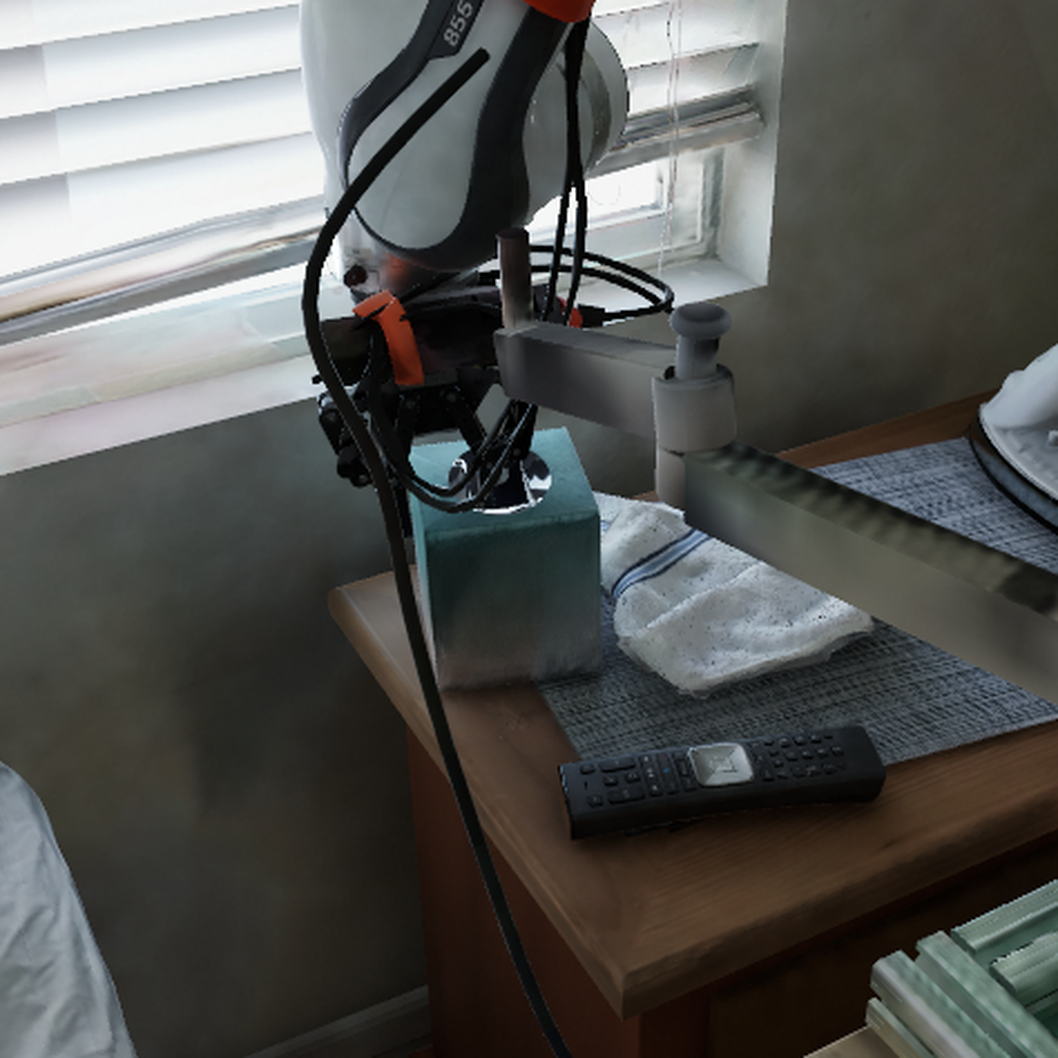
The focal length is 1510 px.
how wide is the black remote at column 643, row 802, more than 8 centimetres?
Nope
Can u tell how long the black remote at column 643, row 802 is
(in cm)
19.0 centimetres
